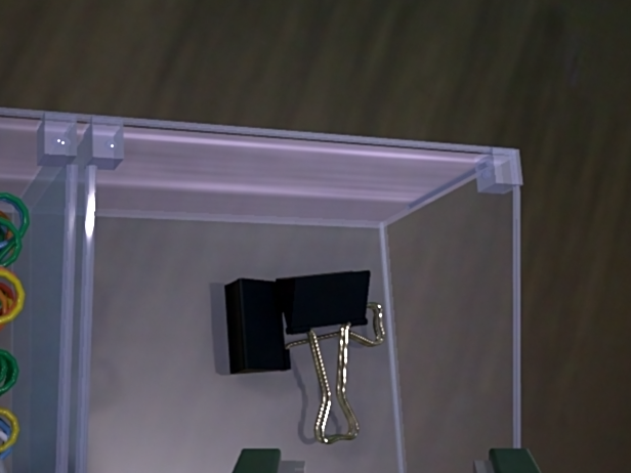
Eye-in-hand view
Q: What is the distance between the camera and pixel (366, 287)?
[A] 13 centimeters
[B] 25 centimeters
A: B
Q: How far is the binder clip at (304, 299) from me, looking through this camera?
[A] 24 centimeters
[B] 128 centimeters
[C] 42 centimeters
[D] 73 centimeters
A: A
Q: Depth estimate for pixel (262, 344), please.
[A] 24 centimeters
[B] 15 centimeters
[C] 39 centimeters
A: A
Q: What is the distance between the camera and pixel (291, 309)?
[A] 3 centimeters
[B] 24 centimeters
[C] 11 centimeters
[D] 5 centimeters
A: B
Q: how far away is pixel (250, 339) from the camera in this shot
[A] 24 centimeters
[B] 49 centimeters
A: A
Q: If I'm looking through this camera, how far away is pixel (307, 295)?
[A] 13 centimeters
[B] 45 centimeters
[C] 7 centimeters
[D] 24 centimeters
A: D
